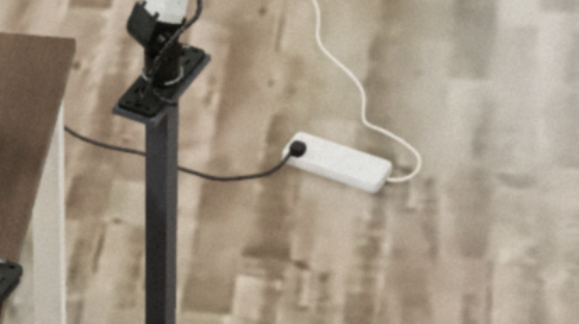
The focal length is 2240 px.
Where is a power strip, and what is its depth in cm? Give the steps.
Location: (322, 164)
Endpoints: (286, 145), (387, 179)
Size in pixels = sqrt((387 - 286)**2 + (179 - 145)**2) = 107 px
Physical size ~ 22.6 cm
Distance from the camera = focal length * physical size / size in pixels = 2240 * 22.6 / 107 = 473.1 cm
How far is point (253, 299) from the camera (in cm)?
449.2
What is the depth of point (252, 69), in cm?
510.9
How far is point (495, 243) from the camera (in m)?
4.626
